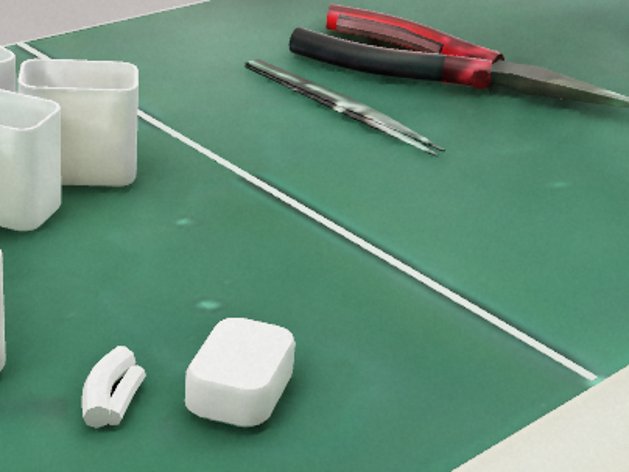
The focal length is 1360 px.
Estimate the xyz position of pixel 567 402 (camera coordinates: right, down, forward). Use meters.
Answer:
(0.081, 0.053, 0.435)

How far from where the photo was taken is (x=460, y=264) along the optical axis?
0.515m

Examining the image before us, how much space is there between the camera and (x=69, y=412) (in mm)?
415

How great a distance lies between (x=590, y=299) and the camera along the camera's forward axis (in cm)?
50.0

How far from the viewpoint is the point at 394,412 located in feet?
1.409

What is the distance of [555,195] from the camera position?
57.2 cm

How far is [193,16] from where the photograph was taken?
0.717m

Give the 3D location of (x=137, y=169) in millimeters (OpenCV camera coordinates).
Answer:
(-72, -27, 559)

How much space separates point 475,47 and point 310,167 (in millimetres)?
144

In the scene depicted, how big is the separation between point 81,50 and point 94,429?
0.298 metres

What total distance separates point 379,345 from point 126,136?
0.460ft

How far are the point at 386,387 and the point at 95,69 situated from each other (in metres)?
0.191

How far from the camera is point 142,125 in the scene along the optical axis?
0.596 metres

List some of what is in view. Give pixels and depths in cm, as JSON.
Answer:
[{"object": "red handled pliers", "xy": [441, 49], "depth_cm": 68.2}, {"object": "steel tweezers", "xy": [394, 130], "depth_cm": 60.7}, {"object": "small white cap", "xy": [220, 379], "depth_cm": 40.9}]

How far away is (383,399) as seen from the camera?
1.427 ft
